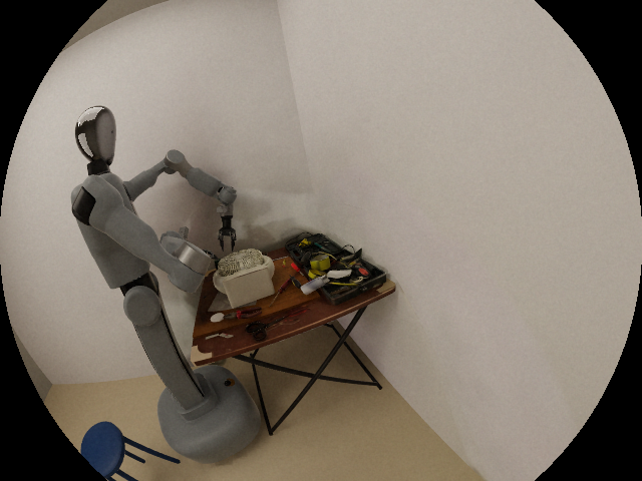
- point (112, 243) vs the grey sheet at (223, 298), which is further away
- The grey sheet at (223, 298) is the farther one.
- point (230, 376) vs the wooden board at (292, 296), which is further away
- Point (230, 376) is the farther one.
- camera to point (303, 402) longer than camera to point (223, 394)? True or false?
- True
